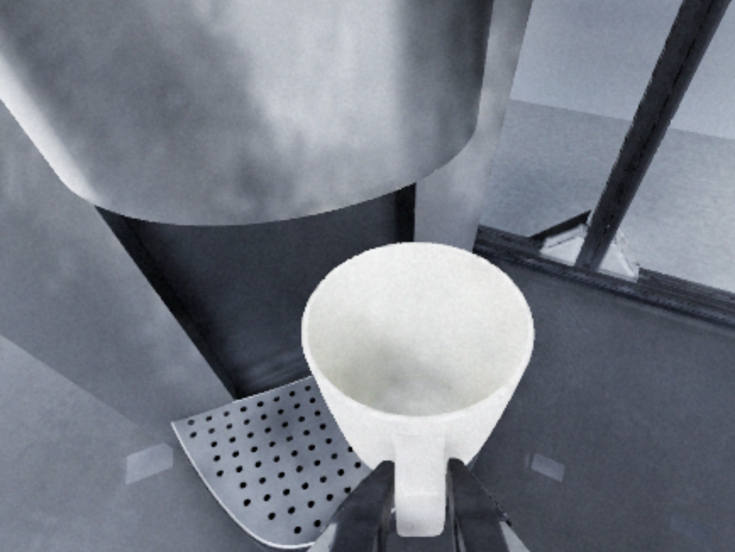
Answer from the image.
(1) Q: distance between pixel x=405, y=275 and the white cup at x=419, y=344 (mm)? Answer in JSON.
Solution: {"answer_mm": 46}
(2) How far does the white cup at x=419, y=344 lie from the point of view of this shot (mm)? Answer in JSON.
Solution: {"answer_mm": 199}
(3) Say the depth of pixel x=39, y=322. In mm, please. Answer in JSON.
Solution: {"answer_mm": 159}
(4) Compute the depth of pixel x=405, y=275 in camera coordinates. In mm, please. Answer in JSON.
Solution: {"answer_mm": 171}
(5) Pixel x=197, y=412 is how far from pixel x=39, y=322 (mm)? Answer in JSON.
Solution: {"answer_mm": 94}
